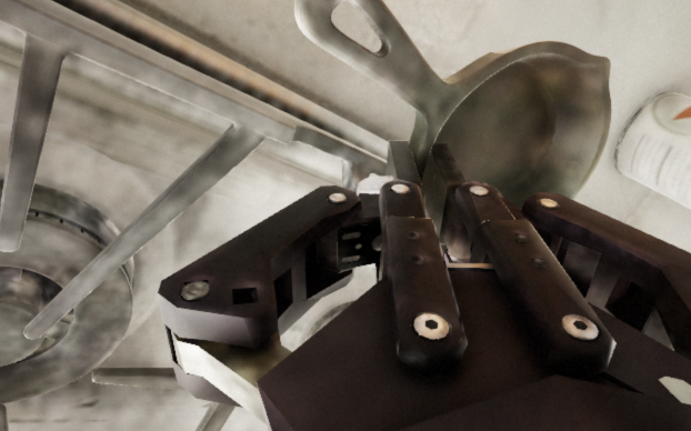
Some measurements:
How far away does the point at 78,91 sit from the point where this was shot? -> 0.201 metres
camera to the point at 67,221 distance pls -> 0.209 metres
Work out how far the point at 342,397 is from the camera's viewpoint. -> 0.072 metres
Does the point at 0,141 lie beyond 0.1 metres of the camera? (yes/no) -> Yes
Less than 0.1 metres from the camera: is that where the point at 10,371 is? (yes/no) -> No
